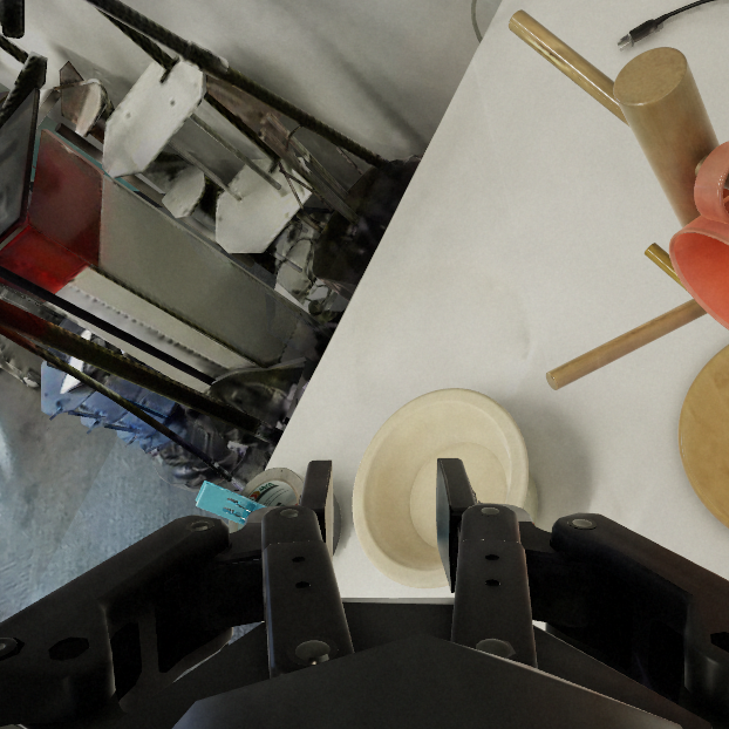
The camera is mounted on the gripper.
the wooden mug tree stand at x=666, y=143-the point at x=69, y=89 closer to camera: wooden mug tree stand at x=666, y=143
the point at x=516, y=218 z distance from camera (centimetres): 70.5
measured depth of the point at x=257, y=540 (centimetres): 15.5
true distance the point at x=516, y=218 to the wooden mug tree stand at x=666, y=143 (centimetres): 47.4
